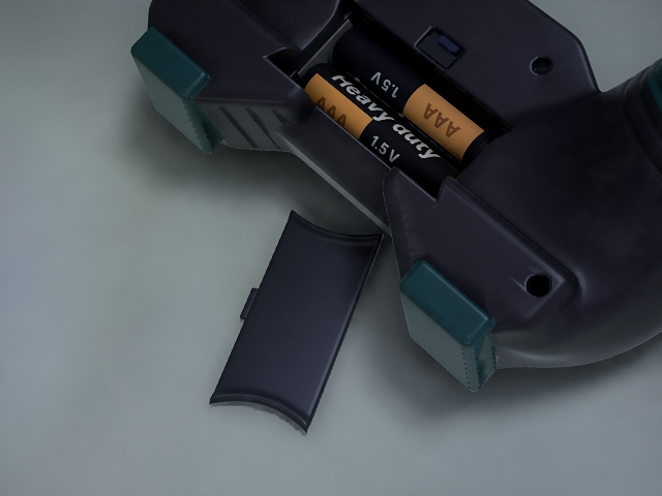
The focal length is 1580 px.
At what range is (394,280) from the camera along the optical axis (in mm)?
349

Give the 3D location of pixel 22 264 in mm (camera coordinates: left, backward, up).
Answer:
(70, -357, -4)

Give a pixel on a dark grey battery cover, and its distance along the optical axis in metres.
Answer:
(296,278), 0.348 metres

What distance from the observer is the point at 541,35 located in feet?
1.08

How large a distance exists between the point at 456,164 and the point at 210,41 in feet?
0.20

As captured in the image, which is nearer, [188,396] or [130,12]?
[188,396]

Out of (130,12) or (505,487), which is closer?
(505,487)

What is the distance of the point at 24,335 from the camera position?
0.35 m

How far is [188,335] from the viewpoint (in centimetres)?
34.5

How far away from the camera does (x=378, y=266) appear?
352 mm

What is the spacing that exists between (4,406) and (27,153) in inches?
2.62

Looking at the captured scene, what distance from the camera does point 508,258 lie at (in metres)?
0.31

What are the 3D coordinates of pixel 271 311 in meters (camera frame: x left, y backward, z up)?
(0.013, -0.344, -0.014)

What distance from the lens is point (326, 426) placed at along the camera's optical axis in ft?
1.09

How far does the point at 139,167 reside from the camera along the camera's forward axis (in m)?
0.37

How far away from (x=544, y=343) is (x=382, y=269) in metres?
0.05

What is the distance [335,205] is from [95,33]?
3.15 inches

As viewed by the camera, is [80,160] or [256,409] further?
[80,160]
